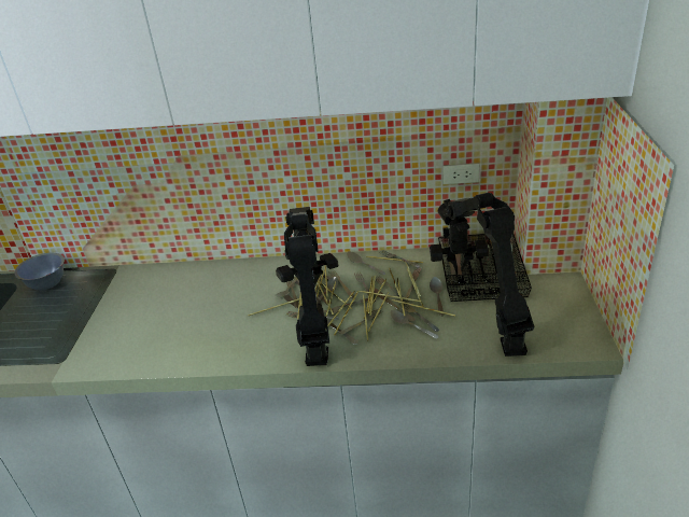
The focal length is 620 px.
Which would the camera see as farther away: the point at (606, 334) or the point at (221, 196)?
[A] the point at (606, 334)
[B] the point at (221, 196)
[B] the point at (221, 196)
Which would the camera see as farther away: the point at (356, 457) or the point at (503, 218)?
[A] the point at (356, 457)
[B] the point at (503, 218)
[A] the point at (356, 457)
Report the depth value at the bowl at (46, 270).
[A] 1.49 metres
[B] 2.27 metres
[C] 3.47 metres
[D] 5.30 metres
[B] 2.27 metres
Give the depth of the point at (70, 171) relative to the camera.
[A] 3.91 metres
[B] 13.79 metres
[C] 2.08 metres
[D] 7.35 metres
[C] 2.08 metres
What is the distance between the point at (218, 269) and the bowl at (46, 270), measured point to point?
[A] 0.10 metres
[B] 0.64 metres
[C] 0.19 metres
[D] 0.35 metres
[B] 0.64 metres
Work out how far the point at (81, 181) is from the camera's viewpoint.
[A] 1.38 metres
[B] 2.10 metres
[B] 2.10 metres
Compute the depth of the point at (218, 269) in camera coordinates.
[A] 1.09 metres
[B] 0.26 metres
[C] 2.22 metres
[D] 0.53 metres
[C] 2.22 metres
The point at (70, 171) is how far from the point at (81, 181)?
0.05 metres
